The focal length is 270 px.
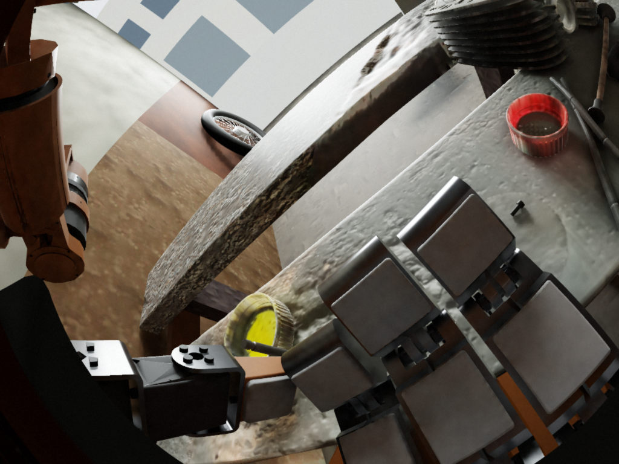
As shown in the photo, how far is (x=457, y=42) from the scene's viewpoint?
22.7 centimetres

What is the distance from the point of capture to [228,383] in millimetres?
93

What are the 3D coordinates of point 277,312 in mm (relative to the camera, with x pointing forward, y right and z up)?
(213, -26, -65)

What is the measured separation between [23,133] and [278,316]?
0.746 feet

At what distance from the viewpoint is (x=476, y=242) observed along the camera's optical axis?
7.2 cm

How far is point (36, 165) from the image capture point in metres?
0.113

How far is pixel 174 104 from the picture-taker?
1494 millimetres

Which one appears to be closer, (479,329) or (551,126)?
(479,329)

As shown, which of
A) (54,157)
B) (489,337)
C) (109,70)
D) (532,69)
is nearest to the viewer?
(489,337)

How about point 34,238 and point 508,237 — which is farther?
point 34,238

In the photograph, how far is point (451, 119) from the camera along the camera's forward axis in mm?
973

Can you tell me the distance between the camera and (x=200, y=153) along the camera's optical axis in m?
1.364

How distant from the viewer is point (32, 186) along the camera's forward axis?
0.117m

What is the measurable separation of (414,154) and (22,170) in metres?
1.151

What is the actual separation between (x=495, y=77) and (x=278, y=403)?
62.6cm

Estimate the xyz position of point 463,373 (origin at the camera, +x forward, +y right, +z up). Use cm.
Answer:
(6.8, 4.8, -4.4)

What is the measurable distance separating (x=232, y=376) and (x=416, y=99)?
1.417 metres
